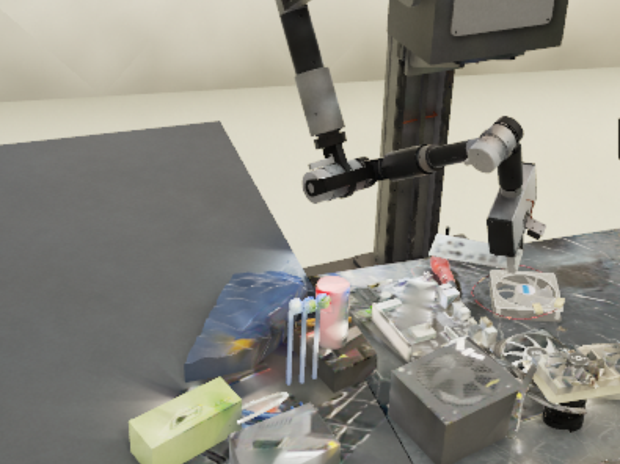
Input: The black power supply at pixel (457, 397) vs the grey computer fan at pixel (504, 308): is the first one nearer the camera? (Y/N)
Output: Y.
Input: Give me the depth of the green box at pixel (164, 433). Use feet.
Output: Around 5.0 feet.
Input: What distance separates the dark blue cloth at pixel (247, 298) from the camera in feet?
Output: Around 6.1 feet.
